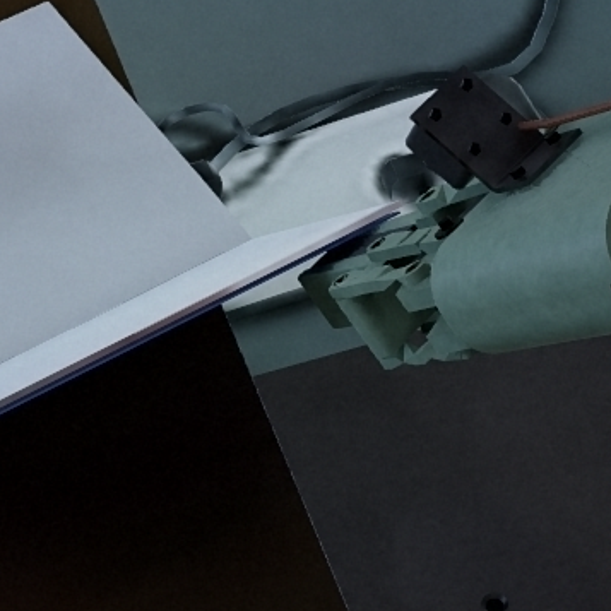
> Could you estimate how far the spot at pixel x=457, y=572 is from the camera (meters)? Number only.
1.76
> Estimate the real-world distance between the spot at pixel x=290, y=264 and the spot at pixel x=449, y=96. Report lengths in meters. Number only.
0.11
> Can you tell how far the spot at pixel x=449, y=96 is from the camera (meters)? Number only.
1.13
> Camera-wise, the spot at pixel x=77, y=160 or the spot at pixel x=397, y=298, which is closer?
spot at pixel x=397, y=298
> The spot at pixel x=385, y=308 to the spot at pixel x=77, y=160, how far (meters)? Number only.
0.25
